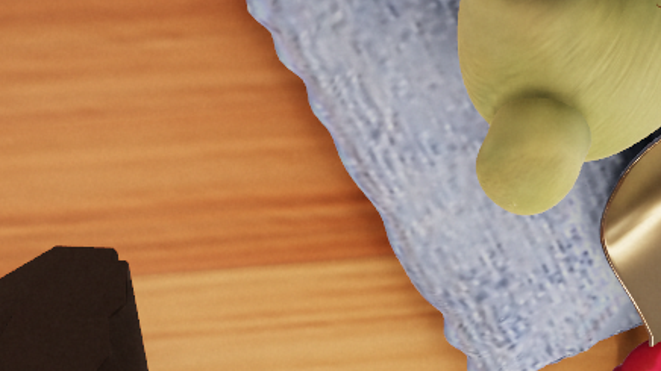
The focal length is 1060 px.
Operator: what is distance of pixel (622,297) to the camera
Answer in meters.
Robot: About 0.176 meters.
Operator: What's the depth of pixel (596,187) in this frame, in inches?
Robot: About 6.5 inches.
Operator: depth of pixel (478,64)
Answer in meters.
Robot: About 0.117 meters.
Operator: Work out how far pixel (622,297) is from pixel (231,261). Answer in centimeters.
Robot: About 6.7 centimeters.
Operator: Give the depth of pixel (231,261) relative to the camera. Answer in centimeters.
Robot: About 18.0 centimeters.
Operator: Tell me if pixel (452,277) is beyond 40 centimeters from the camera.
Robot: No.
